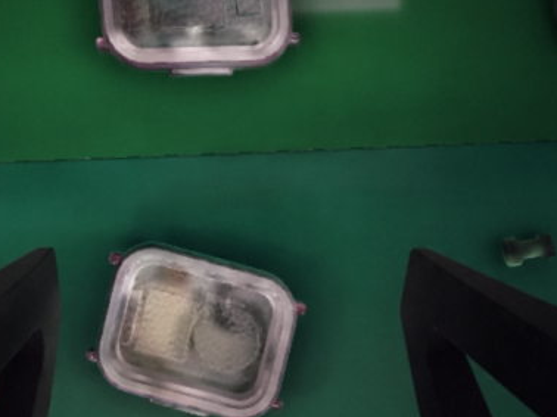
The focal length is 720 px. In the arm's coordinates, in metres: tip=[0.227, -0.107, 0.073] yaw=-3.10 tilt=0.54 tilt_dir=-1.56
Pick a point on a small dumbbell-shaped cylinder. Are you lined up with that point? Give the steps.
Small dumbbell-shaped cylinder: at (543, 242)
Spot straight below the gripper: (216, 255)
Gap right in the picture ≈ 0.082 m
Gap up in the picture ≈ 0.004 m
Picture right, in the arm's axes = (cos(yaw), sin(yaw)) = (cos(-3.10), sin(-3.10)) = (-0.999, -0.042)
Picture up, in the arm's axes = (-sin(yaw), cos(yaw)) = (0.042, -0.999)
Move = gap right * picture right + gap up * picture up = 0.082 * (-0.999, -0.042) + 0.004 * (0.042, -0.999) = (-0.082, -0.007) m
New position = tip + move = (0.227, -0.107) + (-0.082, -0.007) = (0.145, -0.114) m
Distance to move = sqrt((-0.082)^2 + (-0.007)^2) = 0.082 m
Lined up (within 0.02 m)? 0.082 >= 0.02, so no
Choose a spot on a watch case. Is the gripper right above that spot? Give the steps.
Watch case: at (177, 335)
Spot straight below the gripper: (216, 255)
Gap right in the picture ≈ -0.010 m
Gap up in the picture ≈ -0.020 m
Picture right, in the arm's axes = (cos(yaw), sin(yaw)) = (cos(-3.10), sin(-3.10)) = (-0.999, -0.042)
Picture up, in the arm's axes = (-sin(yaw), cos(yaw)) = (0.042, -0.999)
Move = gap right * picture right + gap up * picture up = -0.010 * (-0.999, -0.042) + (-0.020) * (0.042, -0.999) = (0.009, 0.020) m
New position = tip + move = (0.227, -0.107) + (0.009, 0.020) = (0.236, -0.087) m
Distance to move = sqrt(0.009^2 + 0.020^2) = 0.022 m
Lined up (within 0.02 m)? 0.022 >= 0.02, so no
